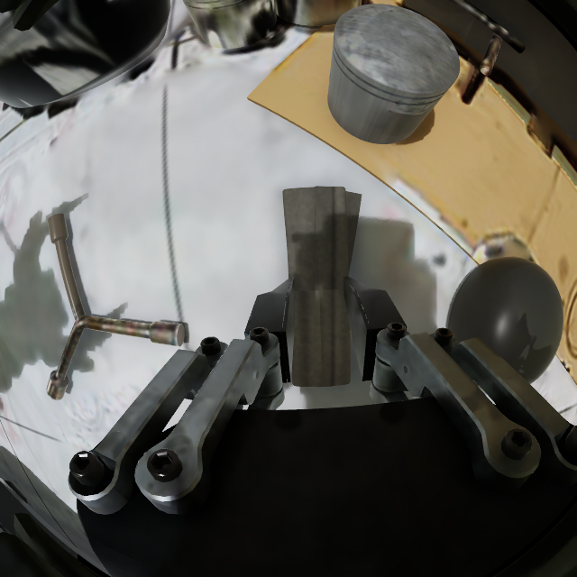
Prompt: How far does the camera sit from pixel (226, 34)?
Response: The camera sees pixel (226, 34) at a depth of 12.0 cm.

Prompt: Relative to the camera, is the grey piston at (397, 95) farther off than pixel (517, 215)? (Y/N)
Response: N

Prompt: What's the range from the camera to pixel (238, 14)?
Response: Measured from the camera, pixel (238, 14) is 10.4 cm away.

